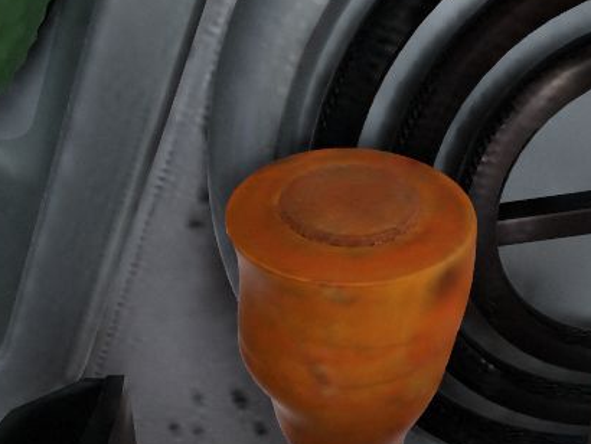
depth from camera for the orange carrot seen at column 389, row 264 9.5 cm
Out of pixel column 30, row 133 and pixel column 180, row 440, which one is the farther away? pixel column 30, row 133
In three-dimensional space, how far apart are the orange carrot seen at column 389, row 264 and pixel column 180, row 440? 9.3 cm
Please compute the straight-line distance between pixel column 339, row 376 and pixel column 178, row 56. 6.0 cm
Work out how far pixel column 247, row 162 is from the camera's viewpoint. 12.8 cm
